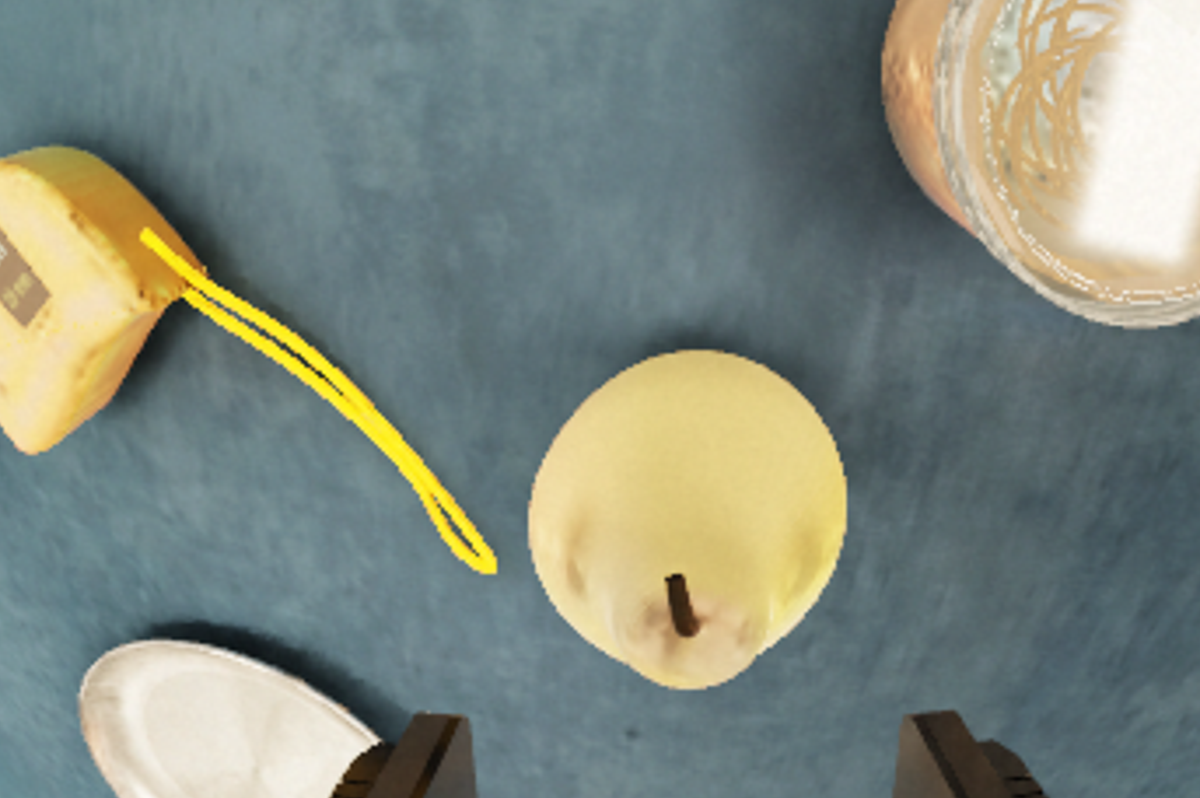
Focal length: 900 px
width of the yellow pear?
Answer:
66 mm
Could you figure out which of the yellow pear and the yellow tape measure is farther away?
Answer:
the yellow tape measure
